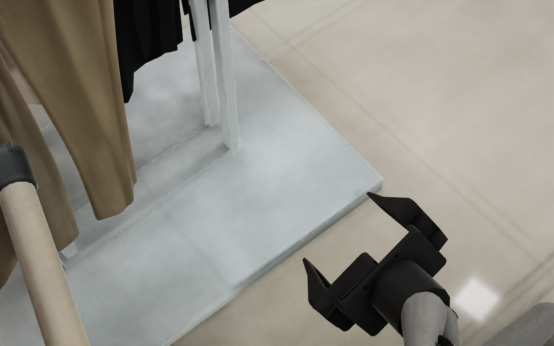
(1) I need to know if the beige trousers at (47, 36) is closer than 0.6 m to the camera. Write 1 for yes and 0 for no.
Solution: 0
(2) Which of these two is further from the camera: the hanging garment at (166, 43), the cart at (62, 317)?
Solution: The more distant is the hanging garment.
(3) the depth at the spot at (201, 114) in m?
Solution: It's about 1.88 m away.
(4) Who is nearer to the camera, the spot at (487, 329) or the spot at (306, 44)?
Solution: The spot at (487, 329) is closer to the camera.
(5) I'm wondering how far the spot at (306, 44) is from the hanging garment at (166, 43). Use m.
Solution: Approximately 0.53 m.
